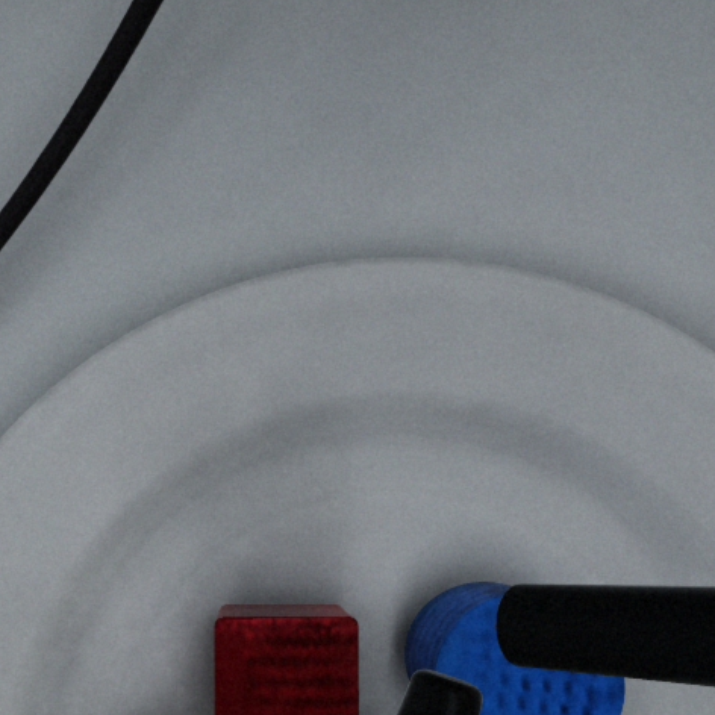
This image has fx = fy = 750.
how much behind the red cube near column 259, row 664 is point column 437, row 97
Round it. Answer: 5 cm
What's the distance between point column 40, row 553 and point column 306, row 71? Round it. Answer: 9 cm
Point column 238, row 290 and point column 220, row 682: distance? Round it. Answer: 6 cm
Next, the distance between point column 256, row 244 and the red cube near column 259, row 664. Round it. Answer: 7 cm
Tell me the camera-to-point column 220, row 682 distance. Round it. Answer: 10 cm
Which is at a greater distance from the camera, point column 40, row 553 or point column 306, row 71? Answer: point column 306, row 71
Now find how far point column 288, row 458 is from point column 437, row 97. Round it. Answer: 7 cm
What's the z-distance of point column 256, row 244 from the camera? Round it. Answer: 13 cm
